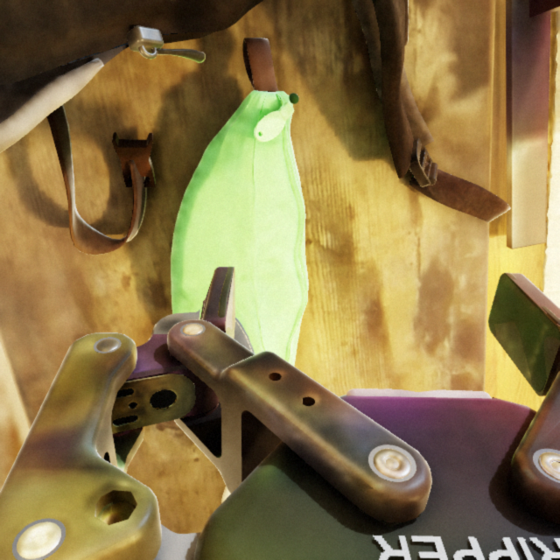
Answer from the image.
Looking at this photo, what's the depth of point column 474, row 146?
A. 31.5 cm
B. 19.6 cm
A.
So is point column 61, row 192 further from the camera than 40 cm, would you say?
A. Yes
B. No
B.
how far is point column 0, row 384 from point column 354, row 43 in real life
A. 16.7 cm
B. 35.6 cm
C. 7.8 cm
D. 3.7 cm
B.
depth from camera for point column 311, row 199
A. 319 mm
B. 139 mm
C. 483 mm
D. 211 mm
A.
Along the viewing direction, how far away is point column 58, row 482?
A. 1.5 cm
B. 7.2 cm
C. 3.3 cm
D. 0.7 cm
B.
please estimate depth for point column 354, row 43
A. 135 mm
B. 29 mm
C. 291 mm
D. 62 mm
C.
